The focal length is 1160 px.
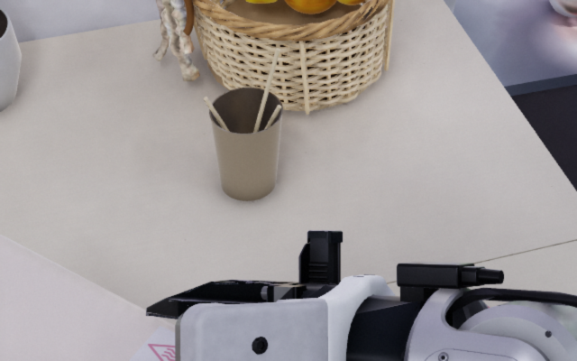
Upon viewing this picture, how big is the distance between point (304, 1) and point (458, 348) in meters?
0.600

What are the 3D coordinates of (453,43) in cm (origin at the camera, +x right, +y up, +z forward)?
(14.3, 11.9, 100.9)

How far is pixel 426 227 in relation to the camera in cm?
84.7

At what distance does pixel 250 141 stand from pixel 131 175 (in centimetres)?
12.2

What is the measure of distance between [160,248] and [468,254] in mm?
221

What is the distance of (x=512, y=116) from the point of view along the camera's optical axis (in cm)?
93.5

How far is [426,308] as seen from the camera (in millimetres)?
430

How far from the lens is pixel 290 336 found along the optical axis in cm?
41.5

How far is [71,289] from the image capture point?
1.869ft

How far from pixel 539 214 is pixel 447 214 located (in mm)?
67

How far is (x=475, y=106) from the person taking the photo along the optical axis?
3.106 ft

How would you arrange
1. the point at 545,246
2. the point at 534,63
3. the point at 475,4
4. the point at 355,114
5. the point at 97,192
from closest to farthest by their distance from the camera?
the point at 545,246, the point at 97,192, the point at 355,114, the point at 534,63, the point at 475,4

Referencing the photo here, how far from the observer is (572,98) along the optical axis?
5.602ft

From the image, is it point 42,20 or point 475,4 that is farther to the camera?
point 475,4

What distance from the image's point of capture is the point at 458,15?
1.777 metres

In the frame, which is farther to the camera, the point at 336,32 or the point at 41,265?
the point at 336,32

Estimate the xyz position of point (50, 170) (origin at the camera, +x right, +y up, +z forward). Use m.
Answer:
(-0.186, 0.008, 0.904)

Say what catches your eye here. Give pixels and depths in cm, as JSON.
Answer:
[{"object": "thin sticks", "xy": [270, 77], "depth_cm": 82.0}]
